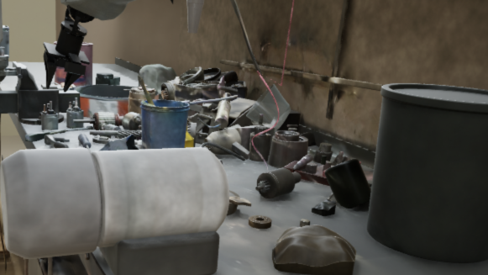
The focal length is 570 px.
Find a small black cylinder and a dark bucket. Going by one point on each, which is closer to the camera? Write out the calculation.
Small black cylinder: pixel (359, 190), depth: about 112.9 cm
Dark bucket: pixel (431, 148), depth: about 86.8 cm
Compare the depths: 86.8 < 112.9
Answer: dark bucket
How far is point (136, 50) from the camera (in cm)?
327.1
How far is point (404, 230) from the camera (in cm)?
92.4
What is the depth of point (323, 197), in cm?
120.5
